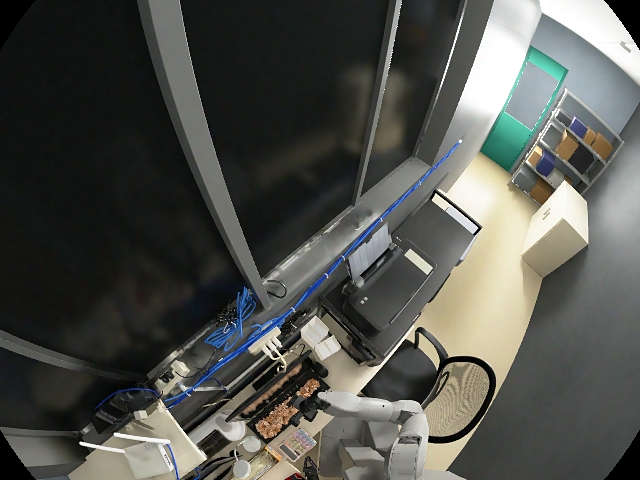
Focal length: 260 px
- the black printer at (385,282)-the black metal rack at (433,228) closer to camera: The black printer
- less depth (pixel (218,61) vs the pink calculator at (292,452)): Pixel (218,61)
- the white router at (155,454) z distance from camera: 0.431 m
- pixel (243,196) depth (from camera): 0.513 m
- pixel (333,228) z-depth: 0.952 m
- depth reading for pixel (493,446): 1.161 m
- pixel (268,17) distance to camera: 0.270 m
